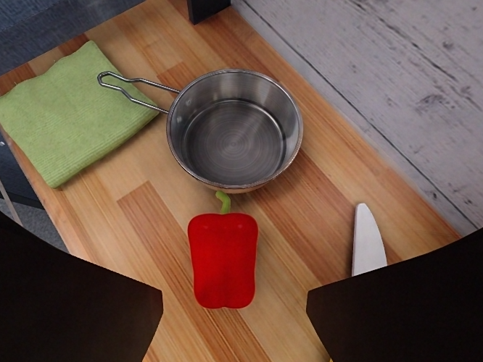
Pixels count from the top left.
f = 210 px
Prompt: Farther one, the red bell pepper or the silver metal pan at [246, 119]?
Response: The silver metal pan.

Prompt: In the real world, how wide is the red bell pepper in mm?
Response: 39 mm.

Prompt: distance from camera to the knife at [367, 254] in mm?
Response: 150 mm.

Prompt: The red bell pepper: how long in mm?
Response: 70 mm.

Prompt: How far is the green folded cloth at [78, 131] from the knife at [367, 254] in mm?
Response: 242 mm.

